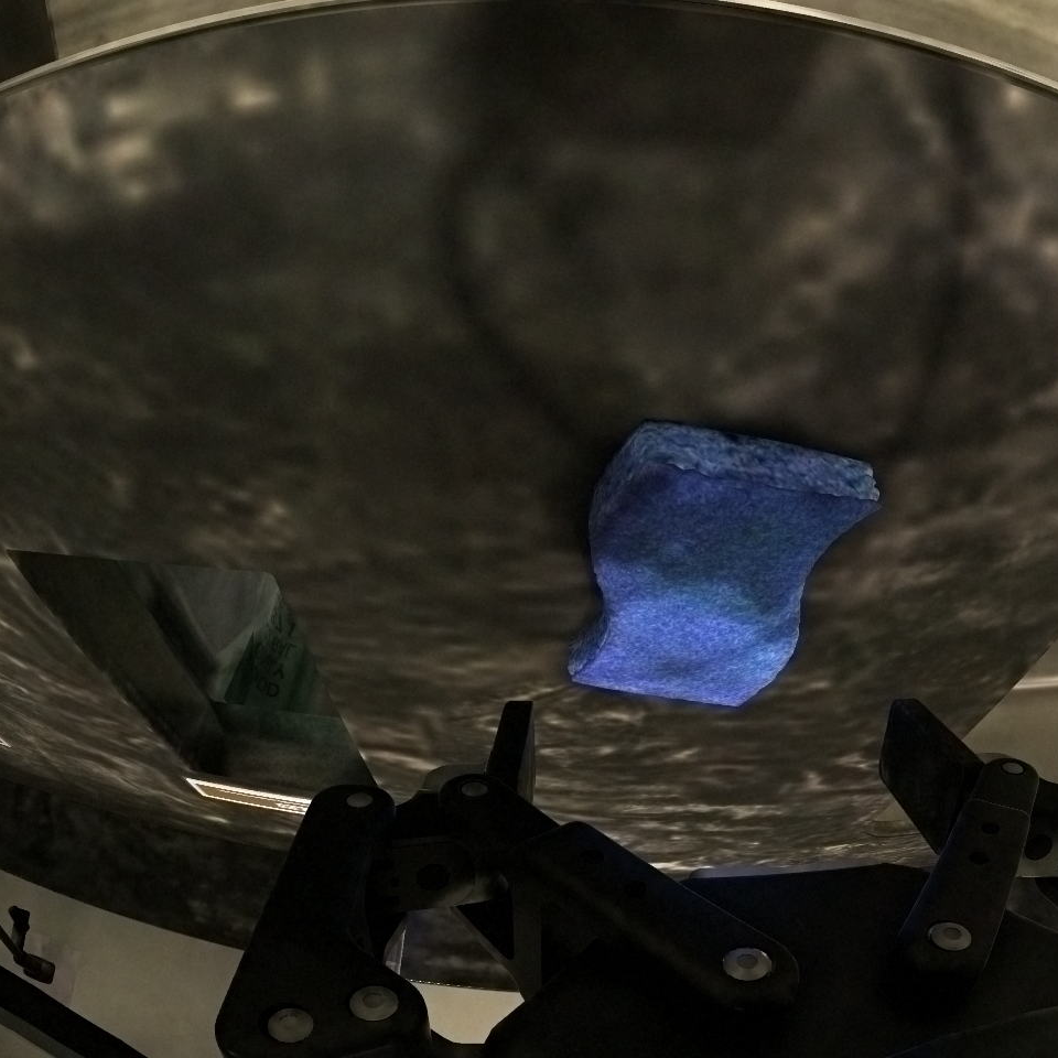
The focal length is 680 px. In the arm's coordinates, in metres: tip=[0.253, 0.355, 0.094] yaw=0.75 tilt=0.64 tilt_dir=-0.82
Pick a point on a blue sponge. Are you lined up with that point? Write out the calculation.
Blue sponge: at (676, 563)
Spot straight below the gripper: (696, 583)
Error right in the picture ~ -0.007 m
Error up in the picture ~ 0.008 m
Picture right, in the arm's axes = (cos(yaw), sin(yaw)) = (cos(0.75), sin(0.75)) = (0.732, 0.682)
Picture up, in the arm's axes = (-sin(yaw), cos(yaw)) = (-0.682, 0.732)
Move = error right * picture right + error up * picture up = -0.007 * (0.732, 0.682) + 0.008 * (-0.682, 0.732) = (-0.011, 0.001) m
Goal = tip + move = (0.253, 0.355) + (-0.011, 0.001) = (0.242, 0.356) m
Distance to move = sqrt((-0.011)**2 + 0.001**2) = 0.011 m
Lined up (within 0.02 m)? 0.011 < 0.02, so yes
